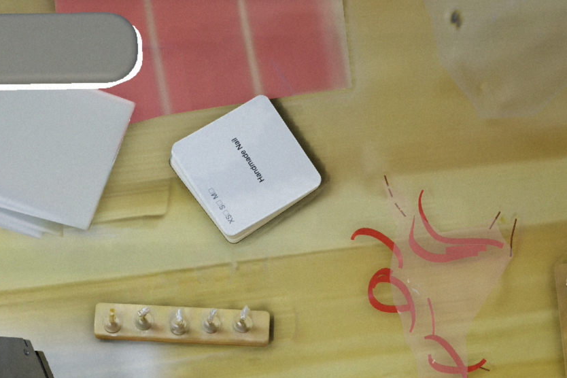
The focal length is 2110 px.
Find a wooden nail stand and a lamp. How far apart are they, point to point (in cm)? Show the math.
Wooden nail stand: pixel (128, 316), depth ≈ 136.3 cm
Lamp: pixel (12, 45), depth ≈ 107.5 cm
Gap across the image ≈ 14.2 cm
Depth gap = 136.3 - 107.5 = 28.8 cm
Total distance = sqrt(gap across the image^2 + depth gap^2) = sqrt(14.2^2 + 28.8^2) = 32.1 cm
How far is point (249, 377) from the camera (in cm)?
136.2
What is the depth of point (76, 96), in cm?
140.1
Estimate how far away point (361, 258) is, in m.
1.387
